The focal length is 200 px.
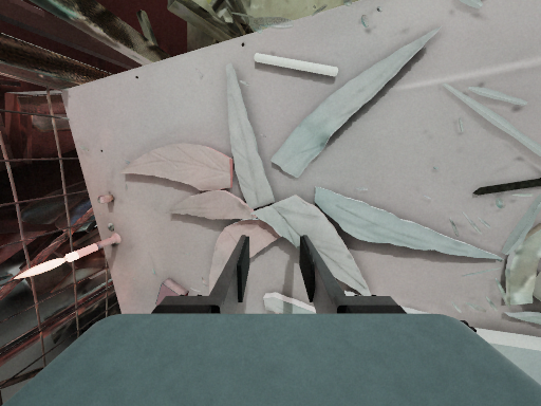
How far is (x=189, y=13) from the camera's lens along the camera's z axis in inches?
25.86

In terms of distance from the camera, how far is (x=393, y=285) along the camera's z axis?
20.6 cm

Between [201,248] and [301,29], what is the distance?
0.878ft

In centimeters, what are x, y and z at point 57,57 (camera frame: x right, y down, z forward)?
(-27.9, -19.1, 26.5)

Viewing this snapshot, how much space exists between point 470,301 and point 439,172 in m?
0.12

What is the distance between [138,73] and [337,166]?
25.8cm

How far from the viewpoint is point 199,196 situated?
24.3cm

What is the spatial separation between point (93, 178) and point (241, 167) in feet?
0.87

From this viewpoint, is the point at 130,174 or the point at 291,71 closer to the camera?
the point at 291,71

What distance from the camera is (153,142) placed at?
0.26 metres

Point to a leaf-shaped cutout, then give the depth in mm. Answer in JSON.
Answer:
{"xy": [295, 219], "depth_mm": 199}

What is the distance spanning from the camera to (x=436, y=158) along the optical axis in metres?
0.17

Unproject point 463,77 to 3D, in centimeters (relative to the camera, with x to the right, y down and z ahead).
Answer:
(14.6, -9.5, 15.3)

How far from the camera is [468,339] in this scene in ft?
0.22

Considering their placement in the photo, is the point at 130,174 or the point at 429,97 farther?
the point at 130,174

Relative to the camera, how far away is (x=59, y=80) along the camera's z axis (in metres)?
0.28

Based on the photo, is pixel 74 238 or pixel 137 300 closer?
pixel 137 300

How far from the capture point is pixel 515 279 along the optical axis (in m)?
0.17
